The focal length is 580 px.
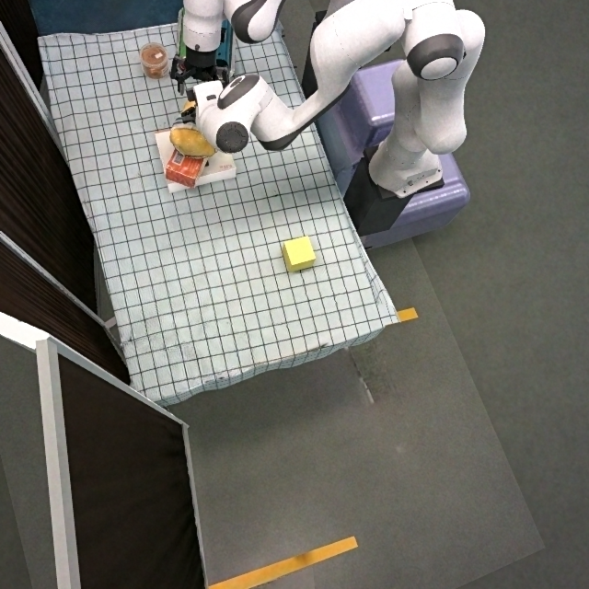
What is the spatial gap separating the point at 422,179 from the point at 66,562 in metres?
1.492

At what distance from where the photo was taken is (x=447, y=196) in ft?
7.037

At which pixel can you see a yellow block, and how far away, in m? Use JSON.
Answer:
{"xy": [294, 254], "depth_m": 1.585}

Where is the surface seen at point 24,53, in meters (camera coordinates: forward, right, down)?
(2.232, -1.039, -0.926)

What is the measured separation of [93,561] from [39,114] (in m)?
1.441

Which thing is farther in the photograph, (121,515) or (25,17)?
(25,17)

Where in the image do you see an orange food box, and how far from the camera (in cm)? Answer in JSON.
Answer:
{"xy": [193, 168], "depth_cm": 158.5}

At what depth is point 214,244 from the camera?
1638 mm

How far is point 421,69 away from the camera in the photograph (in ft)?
3.552

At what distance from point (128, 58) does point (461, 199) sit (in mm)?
1254

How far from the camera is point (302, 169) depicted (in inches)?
68.10

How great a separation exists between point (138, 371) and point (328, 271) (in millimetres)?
588

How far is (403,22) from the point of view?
106.3cm

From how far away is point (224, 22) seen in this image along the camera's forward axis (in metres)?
1.784

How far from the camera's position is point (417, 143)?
151.4 cm

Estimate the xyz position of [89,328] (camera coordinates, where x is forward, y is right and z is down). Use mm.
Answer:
(1837, -648, 106)

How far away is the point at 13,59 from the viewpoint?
1455mm

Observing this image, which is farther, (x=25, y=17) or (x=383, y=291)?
(x=25, y=17)

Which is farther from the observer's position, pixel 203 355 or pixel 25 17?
pixel 25 17
